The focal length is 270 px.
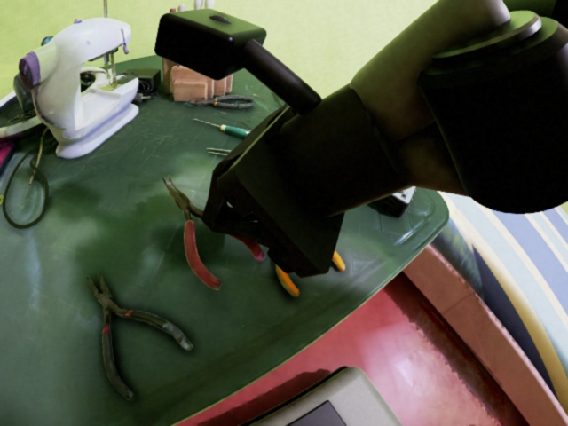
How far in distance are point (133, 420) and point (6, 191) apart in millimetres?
321

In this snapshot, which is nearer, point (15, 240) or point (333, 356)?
point (15, 240)

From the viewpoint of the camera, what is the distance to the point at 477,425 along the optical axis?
0.625 meters

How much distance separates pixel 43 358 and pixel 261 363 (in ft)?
0.600

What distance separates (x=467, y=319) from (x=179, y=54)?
3.397 feet

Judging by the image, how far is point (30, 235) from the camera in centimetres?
19.7

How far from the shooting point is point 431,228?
308 mm

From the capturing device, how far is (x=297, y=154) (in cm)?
11.7

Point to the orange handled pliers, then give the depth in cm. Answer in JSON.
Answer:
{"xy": [287, 282], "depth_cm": 21.9}

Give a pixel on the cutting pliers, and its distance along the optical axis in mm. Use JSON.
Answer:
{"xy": [232, 97], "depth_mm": 426}

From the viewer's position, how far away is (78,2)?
34.2cm

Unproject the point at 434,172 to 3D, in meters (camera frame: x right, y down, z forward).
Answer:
(0.061, -0.016, 0.097)

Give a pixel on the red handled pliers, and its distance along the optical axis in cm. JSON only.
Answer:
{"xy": [201, 273], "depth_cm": 17.2}

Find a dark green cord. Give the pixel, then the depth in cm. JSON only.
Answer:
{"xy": [47, 185], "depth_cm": 23.2}

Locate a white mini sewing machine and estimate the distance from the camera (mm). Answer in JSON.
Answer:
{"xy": [53, 75], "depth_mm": 194}

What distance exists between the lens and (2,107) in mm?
314

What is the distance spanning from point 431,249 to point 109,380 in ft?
2.994

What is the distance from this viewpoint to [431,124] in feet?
0.309

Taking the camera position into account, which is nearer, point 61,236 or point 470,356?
point 61,236

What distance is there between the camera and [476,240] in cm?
69.0

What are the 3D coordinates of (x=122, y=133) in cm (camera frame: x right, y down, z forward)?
(-23.2, -11.4, 32.8)

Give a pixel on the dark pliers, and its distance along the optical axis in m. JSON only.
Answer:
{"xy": [106, 337], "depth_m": 0.156}

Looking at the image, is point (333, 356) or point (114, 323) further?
point (333, 356)
